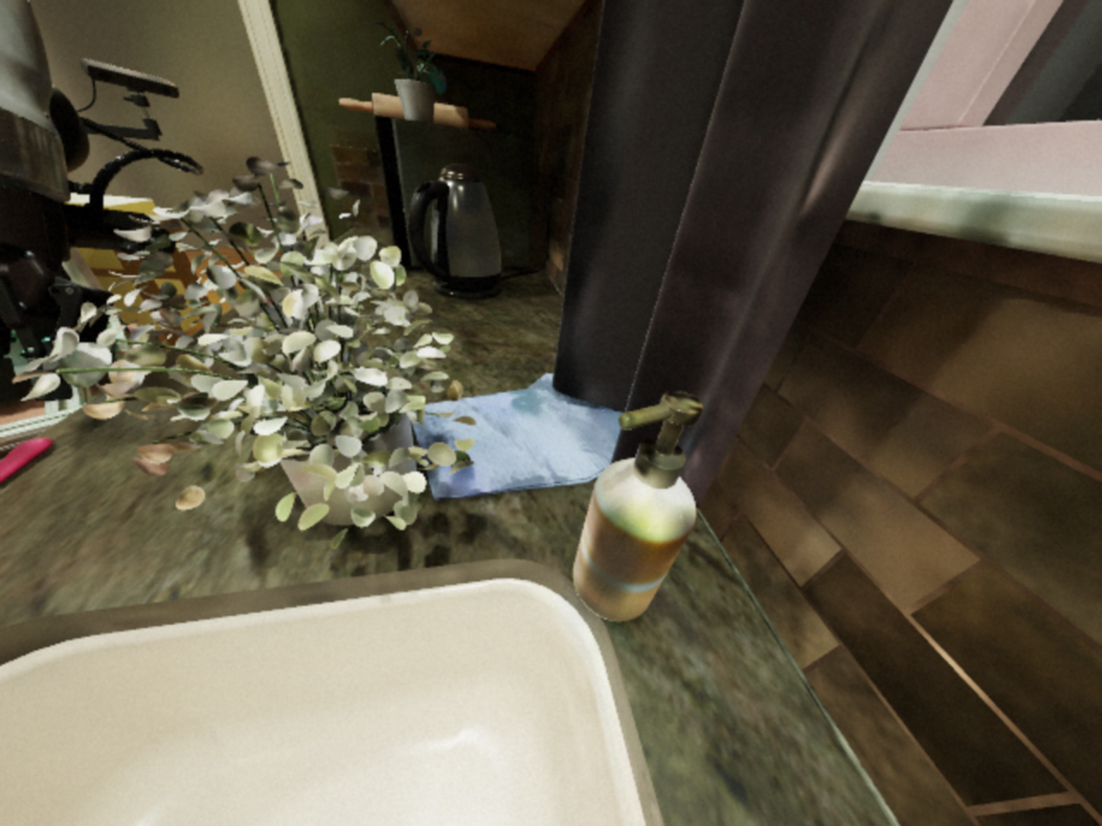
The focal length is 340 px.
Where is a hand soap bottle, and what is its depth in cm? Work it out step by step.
Location: (643, 518)
Edge pixels: (592, 492), (695, 518)
Apparent size = √((695 - 592)² + (518 - 492)²) = 106 px
Real size ≈ 6.0 cm
Depth = focal length × real size / apparent size = 340 × 6.0 / 106 = 19.2 cm
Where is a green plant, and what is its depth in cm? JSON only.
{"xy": [417, 100], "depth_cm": 72.7}
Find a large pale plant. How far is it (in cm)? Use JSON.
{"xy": [338, 468], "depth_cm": 24.3}
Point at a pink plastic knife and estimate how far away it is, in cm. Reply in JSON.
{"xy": [9, 462], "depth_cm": 29.4}
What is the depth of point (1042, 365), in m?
0.13
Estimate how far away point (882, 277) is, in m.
0.18
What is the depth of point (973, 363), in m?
0.15
